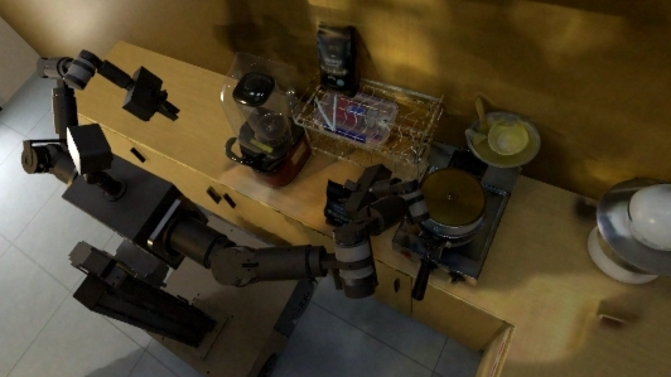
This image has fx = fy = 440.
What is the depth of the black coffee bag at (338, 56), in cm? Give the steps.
True size ≈ 22.4 cm
Opposite edges: (336, 27), (341, 95)
Apparent size = sqrt((341 - 336)^2 + (95 - 27)^2) = 68 px
Distance = focal length * true size / apparent size = 440 * 22.4 / 68 = 144.9 cm
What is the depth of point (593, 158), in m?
1.213
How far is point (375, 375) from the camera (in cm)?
187.7
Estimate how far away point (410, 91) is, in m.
1.395
